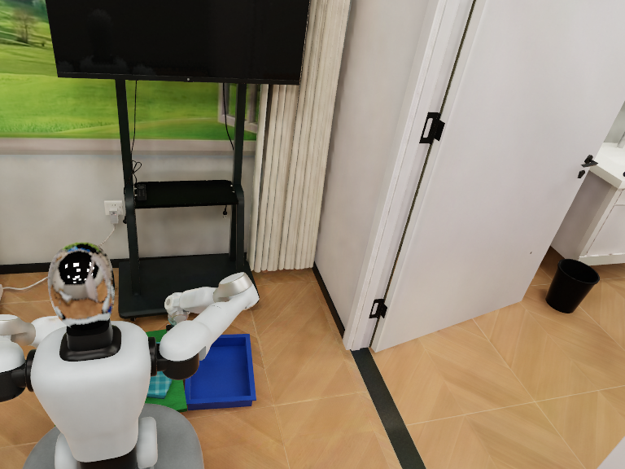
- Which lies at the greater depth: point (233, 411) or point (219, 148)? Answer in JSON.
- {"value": "point (219, 148)"}
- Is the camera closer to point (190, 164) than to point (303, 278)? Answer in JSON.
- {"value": true}
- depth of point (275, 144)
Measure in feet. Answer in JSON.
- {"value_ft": 7.8}
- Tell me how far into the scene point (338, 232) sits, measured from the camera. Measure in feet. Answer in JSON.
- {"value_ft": 8.2}
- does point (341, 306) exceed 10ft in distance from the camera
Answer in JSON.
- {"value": false}
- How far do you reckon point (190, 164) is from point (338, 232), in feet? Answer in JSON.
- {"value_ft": 2.8}
